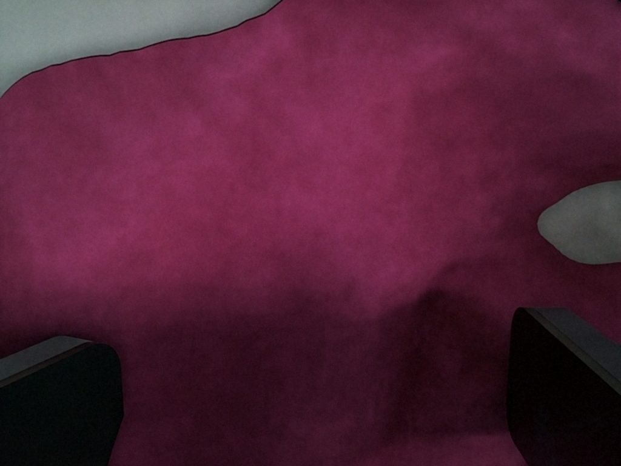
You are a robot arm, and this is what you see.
- Estimate depth: pixel (340, 113).
- 8.7 centimeters or so.
- Distance of pixel (401, 0) from camera < 4 centimeters?
- No
- Estimate how far pixel (398, 216) lies from pixel (324, 148) in the physical scene.
- About 1.5 centimeters apart.
- How far is pixel (398, 216) from where the picture was taken?
- The camera is 9.2 centimeters from pixel (398, 216).
